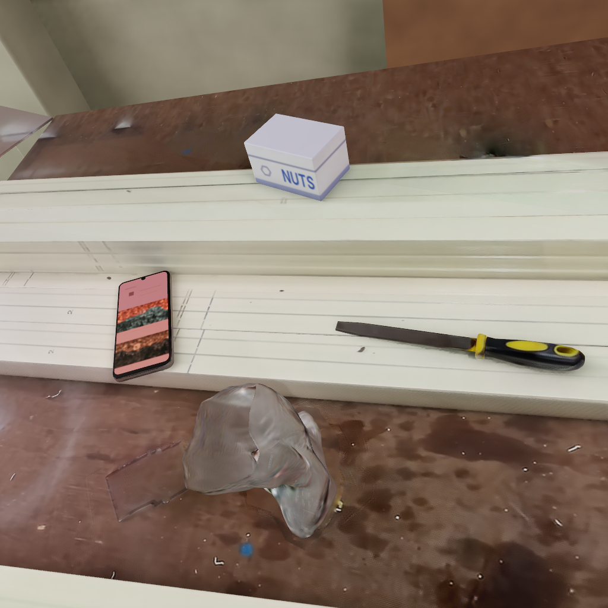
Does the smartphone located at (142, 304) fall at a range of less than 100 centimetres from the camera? yep
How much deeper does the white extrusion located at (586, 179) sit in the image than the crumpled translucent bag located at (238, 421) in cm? 15
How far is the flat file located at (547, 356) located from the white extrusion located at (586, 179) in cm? 31
